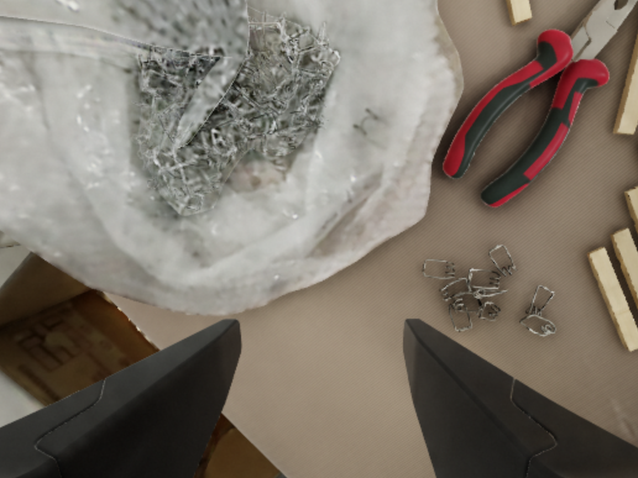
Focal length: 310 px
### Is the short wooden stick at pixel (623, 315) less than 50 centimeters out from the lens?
yes

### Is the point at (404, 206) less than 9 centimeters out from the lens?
no

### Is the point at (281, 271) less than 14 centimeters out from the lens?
no

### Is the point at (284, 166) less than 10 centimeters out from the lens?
no

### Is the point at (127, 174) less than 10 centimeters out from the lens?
no

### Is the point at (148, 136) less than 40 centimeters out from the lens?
yes

